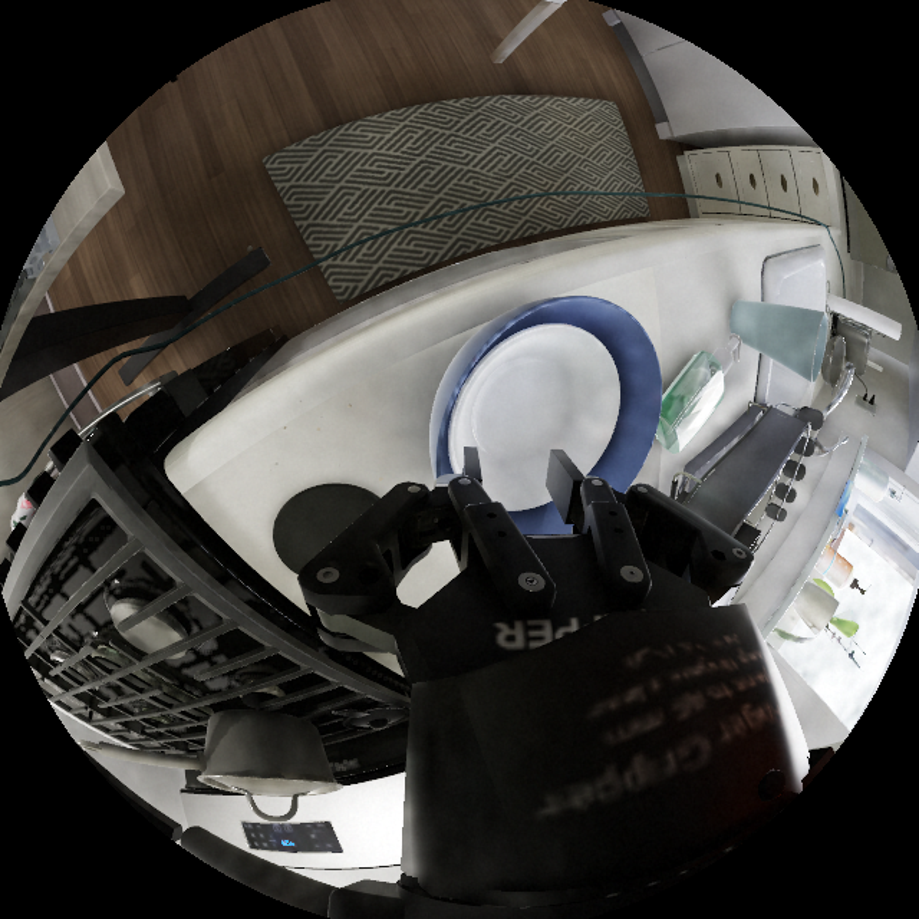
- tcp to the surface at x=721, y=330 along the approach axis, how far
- 18.1 cm
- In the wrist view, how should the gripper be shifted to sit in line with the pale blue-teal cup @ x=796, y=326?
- 34.4 cm right, 12.4 cm up
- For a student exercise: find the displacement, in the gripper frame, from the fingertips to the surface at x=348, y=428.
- 9.9 cm left, 0.7 cm up, 4.2 cm forward
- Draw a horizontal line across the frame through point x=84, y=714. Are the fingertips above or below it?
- above
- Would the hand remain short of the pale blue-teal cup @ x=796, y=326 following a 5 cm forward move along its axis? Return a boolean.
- true
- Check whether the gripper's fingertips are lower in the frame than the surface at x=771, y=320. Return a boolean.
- true
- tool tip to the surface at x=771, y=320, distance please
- 37.8 cm
